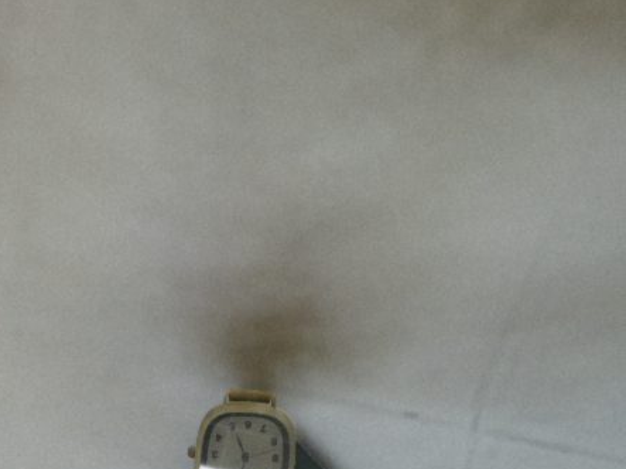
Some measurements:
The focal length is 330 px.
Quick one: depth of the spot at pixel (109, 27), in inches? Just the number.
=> 6.1
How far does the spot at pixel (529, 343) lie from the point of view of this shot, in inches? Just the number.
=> 8.6
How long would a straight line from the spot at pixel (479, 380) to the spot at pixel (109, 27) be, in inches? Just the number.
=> 11.2
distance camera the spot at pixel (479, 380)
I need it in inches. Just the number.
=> 8.5
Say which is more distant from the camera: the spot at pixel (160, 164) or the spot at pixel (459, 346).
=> spot at pixel (459, 346)
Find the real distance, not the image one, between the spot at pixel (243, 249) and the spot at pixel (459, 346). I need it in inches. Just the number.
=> 5.6
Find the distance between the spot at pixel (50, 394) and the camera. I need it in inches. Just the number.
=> 6.6
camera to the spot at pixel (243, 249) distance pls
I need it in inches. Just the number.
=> 7.1
